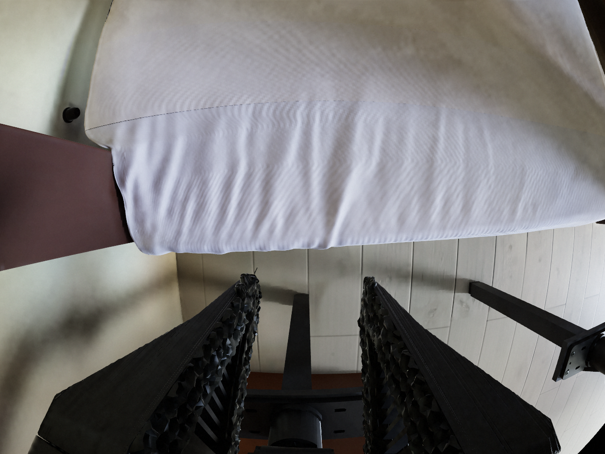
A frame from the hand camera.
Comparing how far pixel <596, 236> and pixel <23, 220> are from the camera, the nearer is pixel <23, 220>.
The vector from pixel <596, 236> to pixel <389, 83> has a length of 132 centimeters.
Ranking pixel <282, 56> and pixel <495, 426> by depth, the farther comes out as pixel <282, 56>.
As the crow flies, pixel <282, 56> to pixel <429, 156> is 20 centimeters.
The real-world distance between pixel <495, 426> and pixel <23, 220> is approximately 27 centimeters.
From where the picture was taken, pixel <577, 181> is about 28 centimeters away.
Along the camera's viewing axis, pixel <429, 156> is 29 centimeters out.
